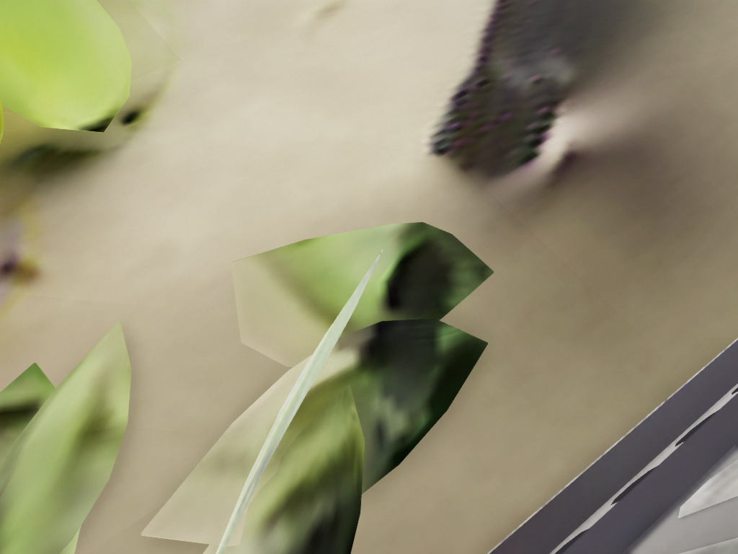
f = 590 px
1. what depth is the leaf near column 62, row 469 at
Give it in meters.
0.154
2. Can you measure the leaf near column 62, row 469 to the spot at pixel column 21, row 467 in meters?
0.011
3. Give me the depth of the spot at pixel column 84, row 478. Give it in meters.
0.152
